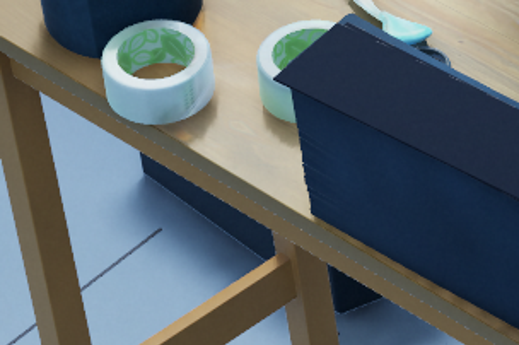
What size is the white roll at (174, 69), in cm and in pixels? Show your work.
True size ≈ 10.5 cm
Opposite edges: (104, 79), (213, 64)
Apparent size = √((213 − 104)² + (79 − 64)²) = 110 px
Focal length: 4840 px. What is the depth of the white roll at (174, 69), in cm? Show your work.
Distance = focal length × true size / apparent size = 4840 × 10.5 / 110 = 462.0 cm
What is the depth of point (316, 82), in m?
4.407
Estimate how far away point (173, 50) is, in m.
4.720
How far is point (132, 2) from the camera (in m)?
4.694
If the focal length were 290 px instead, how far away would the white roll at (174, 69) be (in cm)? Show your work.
Distance = focal length × true size / apparent size = 290 × 10.5 / 110 = 27.7 cm
